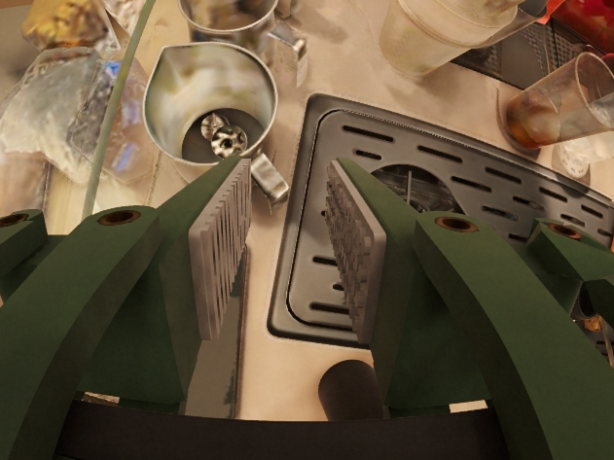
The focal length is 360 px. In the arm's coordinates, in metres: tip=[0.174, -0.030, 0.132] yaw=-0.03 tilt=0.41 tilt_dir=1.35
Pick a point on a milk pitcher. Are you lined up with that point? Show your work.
Milk pitcher: pixel (222, 14)
Where the gripper would land: (271, 221)
Gap right in the image ≈ -0.043 m
Gap up in the image ≈ 0.160 m
Image right, in the arm's axes = (cos(yaw), sin(yaw)) = (cos(-0.03), sin(-0.03)) = (1.000, -0.030)
Image up, in the arm's axes = (-sin(yaw), cos(yaw)) = (0.030, 1.000)
Move = gap right × image right + gap up × image up = -0.043 × (1.000, -0.030) + 0.160 × (0.030, 1.000) = (-0.038, 0.161) m
Target = tip + move = (0.174, -0.030) + (-0.038, 0.161) = (0.136, 0.131) m
Length of the move = √((-0.038)² + 0.161²) = 0.165 m
Lined up (within 0.02 m)? 0.165 ≥ 0.02, so no
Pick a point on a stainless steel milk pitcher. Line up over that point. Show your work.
Stainless steel milk pitcher: pixel (240, 97)
Where the gripper would land: (271, 221)
Gap right in the image ≈ -0.026 m
Gap up in the image ≈ 0.091 m
Image right, in the arm's axes = (cos(yaw), sin(yaw)) = (cos(-0.03), sin(-0.03)) = (1.000, -0.030)
Image up, in the arm's axes = (-sin(yaw), cos(yaw)) = (0.030, 1.000)
Move = gap right × image right + gap up × image up = -0.026 × (1.000, -0.030) + 0.091 × (0.030, 1.000) = (-0.023, 0.092) m
Target = tip + move = (0.174, -0.030) + (-0.023, 0.092) = (0.151, 0.062) m
Length of the move = √((-0.023)² + 0.092²) = 0.095 m
Already lined up (within 0.02 m)? 0.095 ≥ 0.02, so no
